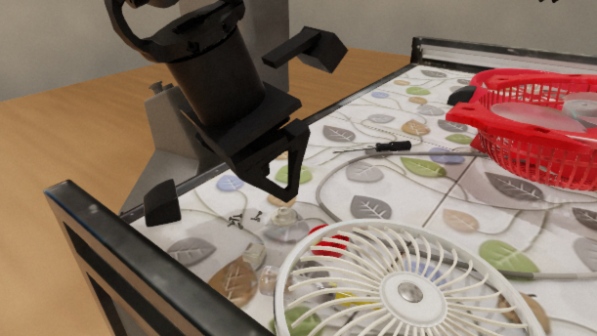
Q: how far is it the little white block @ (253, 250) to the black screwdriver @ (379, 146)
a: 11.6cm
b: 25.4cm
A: b
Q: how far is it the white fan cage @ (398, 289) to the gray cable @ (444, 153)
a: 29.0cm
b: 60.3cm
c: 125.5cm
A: a
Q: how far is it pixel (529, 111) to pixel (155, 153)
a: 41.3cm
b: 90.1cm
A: b
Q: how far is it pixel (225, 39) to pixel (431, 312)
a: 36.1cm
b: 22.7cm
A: b
